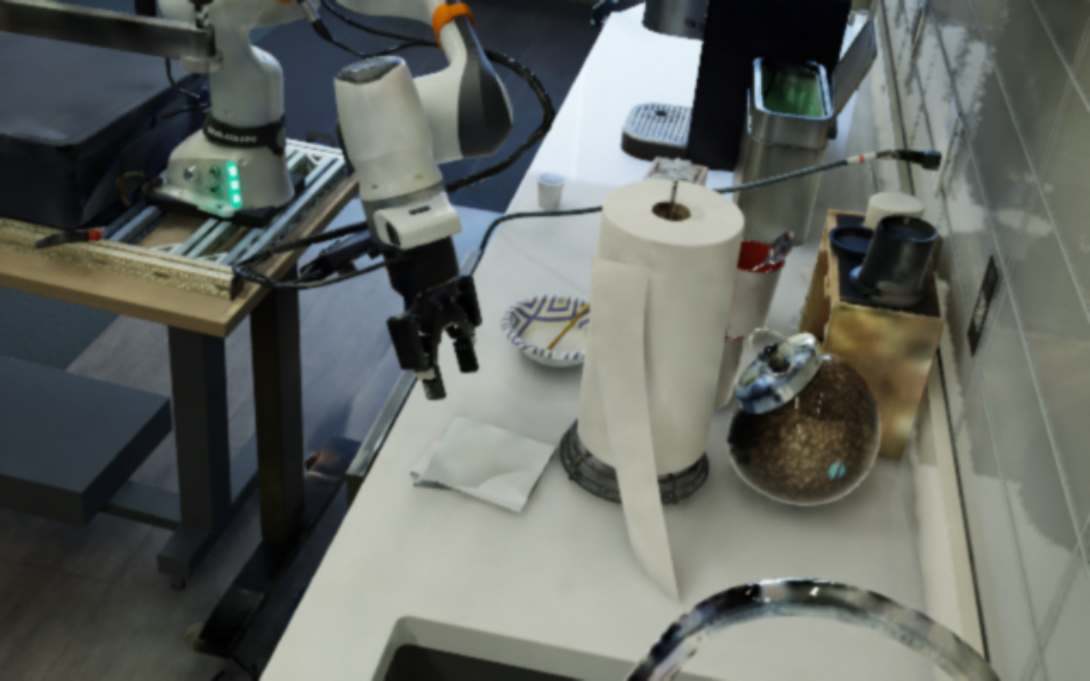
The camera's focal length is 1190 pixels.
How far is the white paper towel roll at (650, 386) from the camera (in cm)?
126.9
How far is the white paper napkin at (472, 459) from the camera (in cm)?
136.6
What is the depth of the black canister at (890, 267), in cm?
138.4
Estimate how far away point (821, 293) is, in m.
1.592
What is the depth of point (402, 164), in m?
1.186
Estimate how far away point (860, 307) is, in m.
1.326
